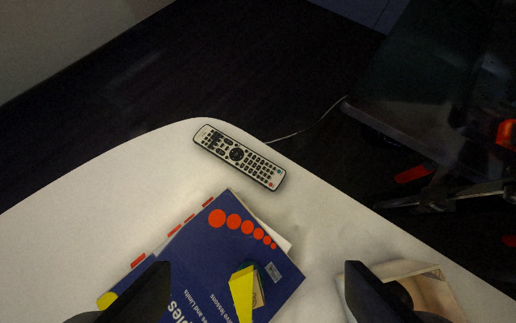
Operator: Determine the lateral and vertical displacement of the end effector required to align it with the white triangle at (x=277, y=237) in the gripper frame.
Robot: To center the white triangle at (x=277, y=237) on the tool axis, the gripper moves 3.2 cm to the right and 6.2 cm down.
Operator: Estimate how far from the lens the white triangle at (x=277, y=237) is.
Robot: That's 27.3 cm.
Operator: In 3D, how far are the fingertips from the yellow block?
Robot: About 9.4 cm straight-line.
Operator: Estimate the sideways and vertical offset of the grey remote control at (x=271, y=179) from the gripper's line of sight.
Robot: Go 2.6 cm to the right and 2.4 cm up.
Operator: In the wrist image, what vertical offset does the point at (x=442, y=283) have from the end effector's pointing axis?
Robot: 11.1 cm down.
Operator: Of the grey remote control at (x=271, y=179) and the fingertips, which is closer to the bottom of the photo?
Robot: The fingertips are nearer the bottom of the photo than the grey remote control at (x=271, y=179).
